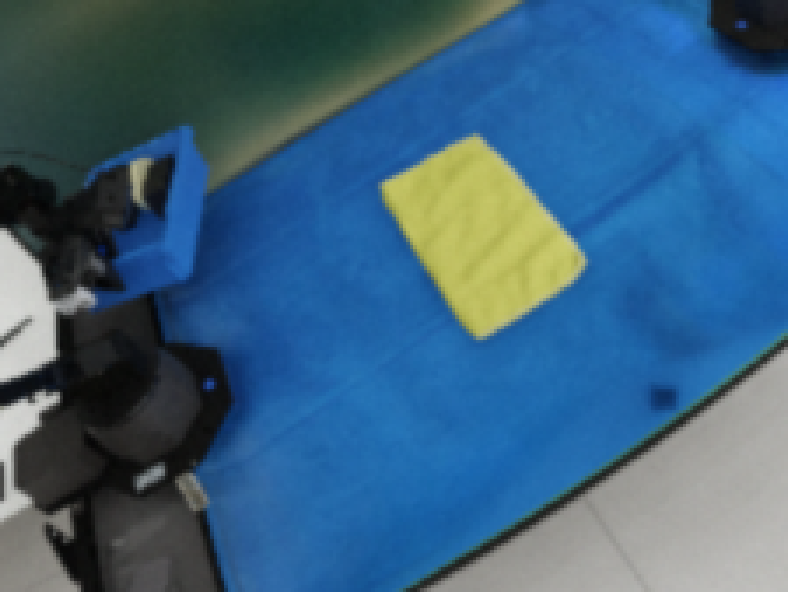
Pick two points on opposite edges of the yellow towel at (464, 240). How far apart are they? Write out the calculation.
True size ≈ 15.1 cm
Edge pixels: (423, 267), (535, 196)
Size in the image = √((535 − 423)² + (267 − 196)²) = 133 px
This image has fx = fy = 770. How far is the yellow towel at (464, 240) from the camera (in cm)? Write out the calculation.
Depth = focal length × true size / size in the image = 770 × 15.1 / 133 = 87.4 cm
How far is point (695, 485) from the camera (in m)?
1.248
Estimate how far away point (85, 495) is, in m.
0.833
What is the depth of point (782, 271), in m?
0.656
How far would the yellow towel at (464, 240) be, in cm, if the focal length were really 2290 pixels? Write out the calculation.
Depth = focal length × true size / size in the image = 2290 × 15.1 / 133 = 260.0 cm
